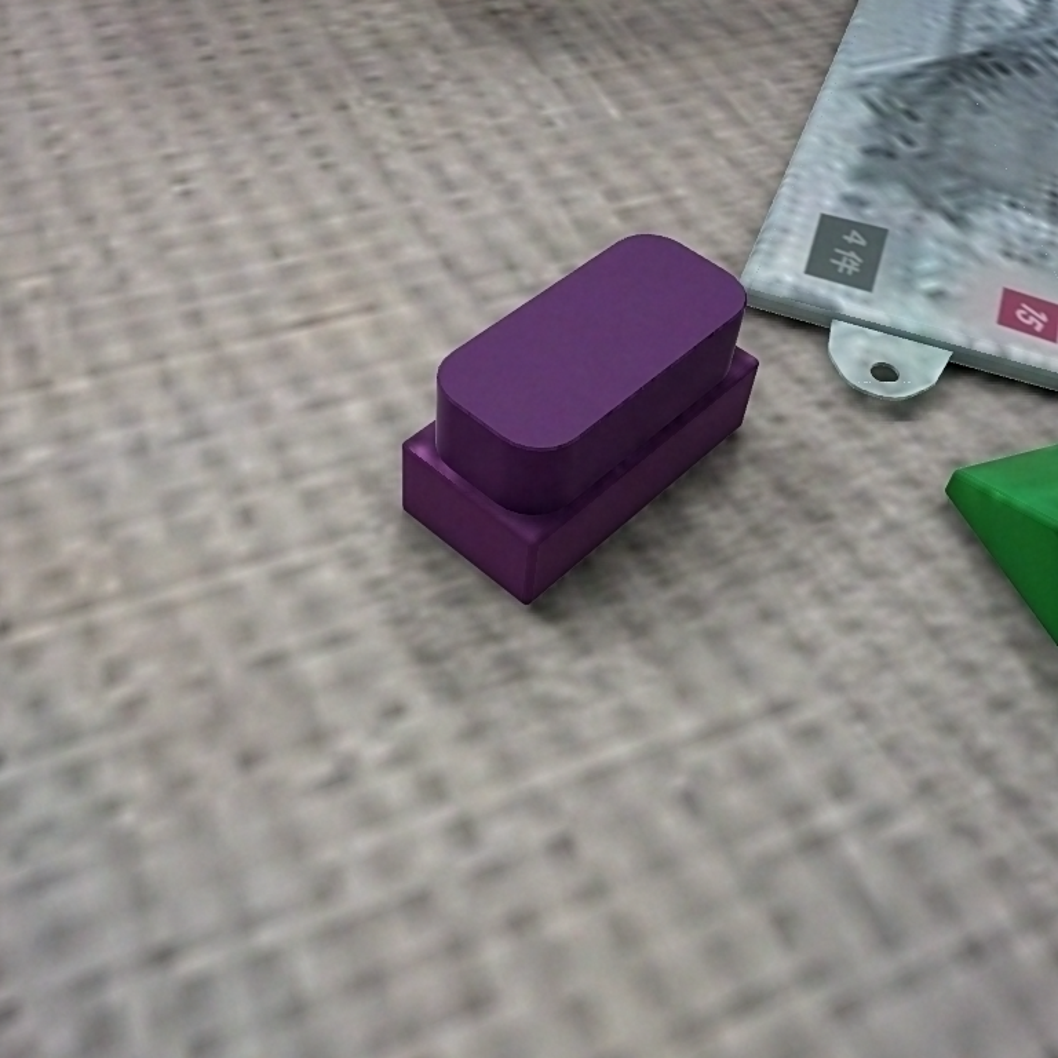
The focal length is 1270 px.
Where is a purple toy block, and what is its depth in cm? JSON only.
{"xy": [520, 481], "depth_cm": 20.7}
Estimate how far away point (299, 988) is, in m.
0.18
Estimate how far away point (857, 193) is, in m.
0.30
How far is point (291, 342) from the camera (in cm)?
26.3
